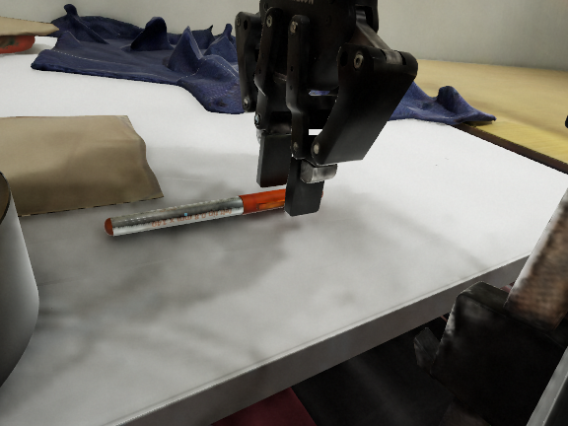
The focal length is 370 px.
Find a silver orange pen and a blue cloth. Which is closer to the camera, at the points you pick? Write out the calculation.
Silver orange pen: at (158, 218), depth ~ 20.3 cm
Blue cloth: at (111, 56), depth ~ 56.8 cm
Compare the depths: 20.3 < 56.8
Closer: silver orange pen
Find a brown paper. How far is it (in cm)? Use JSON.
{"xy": [98, 148], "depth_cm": 28.2}
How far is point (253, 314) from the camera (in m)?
0.165
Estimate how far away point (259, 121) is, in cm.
22.7
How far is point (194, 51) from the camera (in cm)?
52.9
